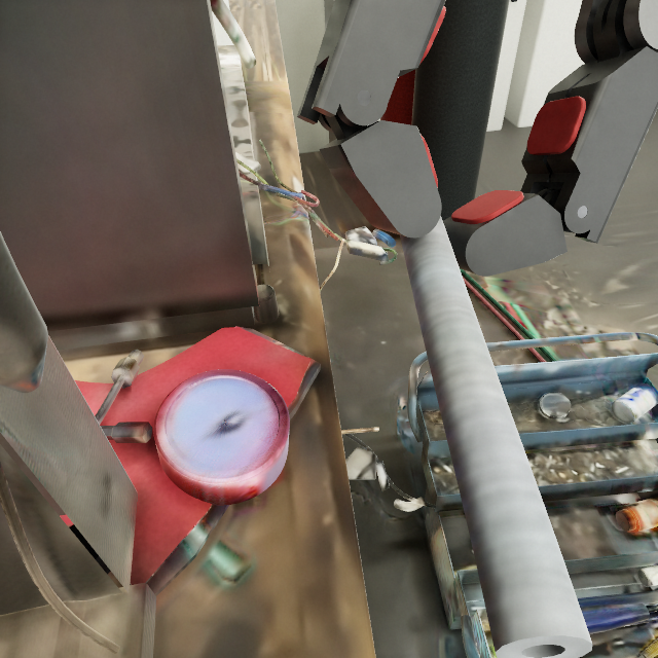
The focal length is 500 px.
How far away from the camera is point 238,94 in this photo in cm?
63.8

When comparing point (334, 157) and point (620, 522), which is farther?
point (620, 522)

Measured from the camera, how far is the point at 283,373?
1.060 feet

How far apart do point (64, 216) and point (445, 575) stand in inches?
29.50

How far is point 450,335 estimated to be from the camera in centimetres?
18.9

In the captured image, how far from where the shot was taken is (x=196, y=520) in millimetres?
251

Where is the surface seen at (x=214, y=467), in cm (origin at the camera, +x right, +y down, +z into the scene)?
(-5.8, 7.0, 25.1)

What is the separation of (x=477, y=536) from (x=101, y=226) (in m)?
0.268

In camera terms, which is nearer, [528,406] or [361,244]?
[361,244]

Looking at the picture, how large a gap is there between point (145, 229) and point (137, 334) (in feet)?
0.311

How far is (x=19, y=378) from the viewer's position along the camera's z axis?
0.105 m

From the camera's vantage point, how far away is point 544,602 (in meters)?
0.122

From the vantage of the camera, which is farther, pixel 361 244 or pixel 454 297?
pixel 361 244

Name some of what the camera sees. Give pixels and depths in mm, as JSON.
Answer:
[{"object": "bottle", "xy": [644, 515], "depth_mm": 862}, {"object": "white container", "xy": [631, 399], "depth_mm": 837}, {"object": "light grey tube", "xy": [503, 522], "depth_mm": 138}, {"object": "red pressure gauge", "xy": [202, 446], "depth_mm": 258}]

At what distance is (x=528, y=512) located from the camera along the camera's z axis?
13.9 cm

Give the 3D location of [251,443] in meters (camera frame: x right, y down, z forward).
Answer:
(-0.041, 0.060, 0.262)

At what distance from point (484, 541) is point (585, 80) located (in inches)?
8.83

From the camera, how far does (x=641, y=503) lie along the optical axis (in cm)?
88.2
